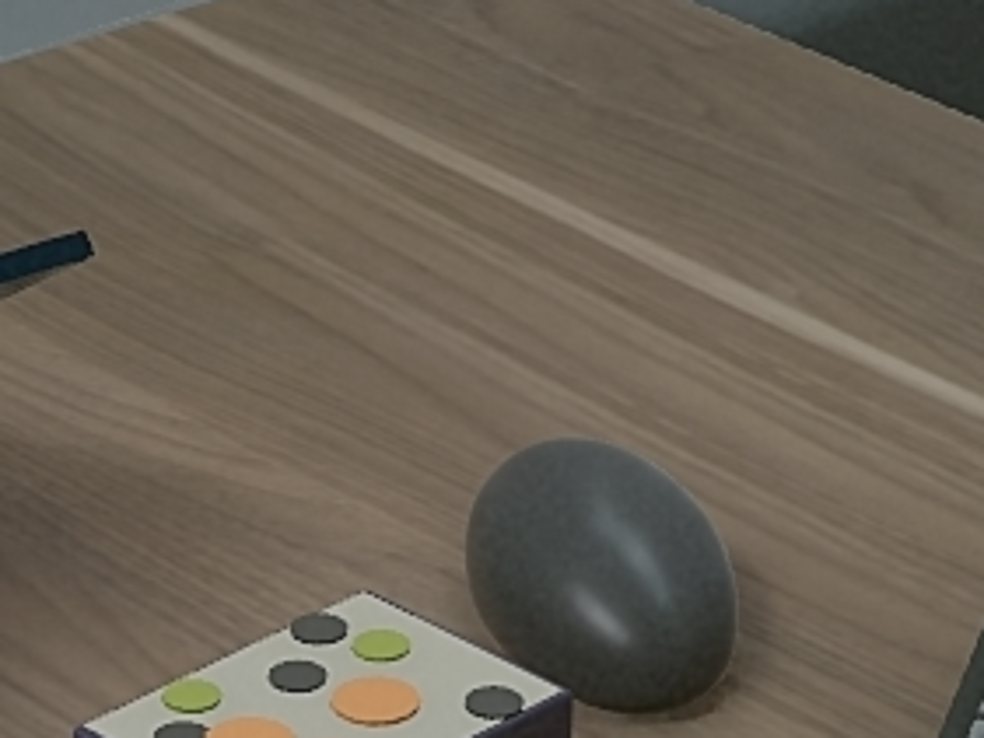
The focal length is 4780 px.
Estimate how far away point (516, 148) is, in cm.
156.1
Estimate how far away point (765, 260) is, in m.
1.489
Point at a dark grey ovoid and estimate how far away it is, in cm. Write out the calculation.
Position in the image: (642, 617)
Edges: (465, 575), (735, 575)
Apparent size = 735 − 465 = 270 px
Physical size ≈ 7.4 cm
Distance from the camera = focal length × physical size ÷ apparent size = 4780 × 7.4 ÷ 270 = 131.0 cm
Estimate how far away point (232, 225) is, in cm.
150.7
